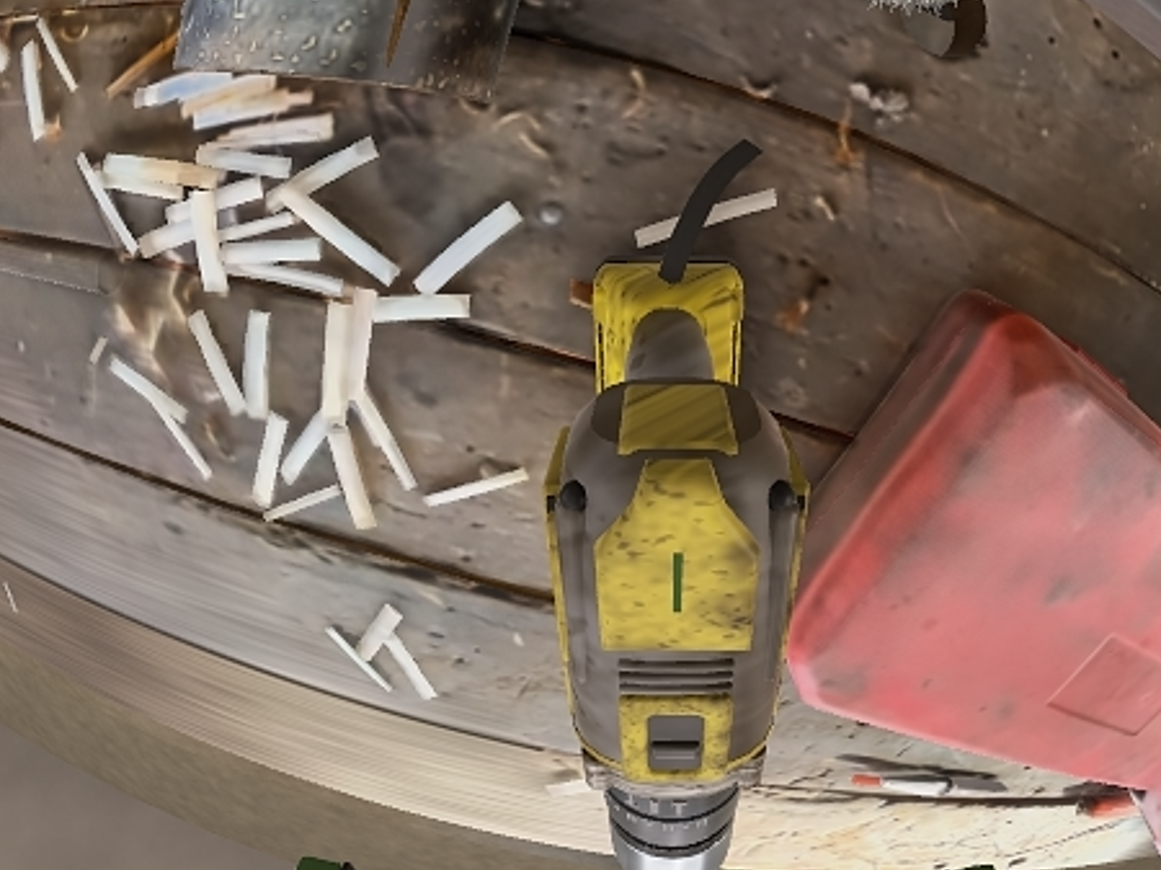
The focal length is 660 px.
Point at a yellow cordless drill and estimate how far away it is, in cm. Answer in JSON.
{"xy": [679, 450], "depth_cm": 11.8}
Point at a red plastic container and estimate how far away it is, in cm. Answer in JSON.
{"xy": [1007, 494], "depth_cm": 27.6}
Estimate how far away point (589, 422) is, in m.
0.129
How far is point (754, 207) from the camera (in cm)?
30.0
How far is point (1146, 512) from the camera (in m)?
0.284
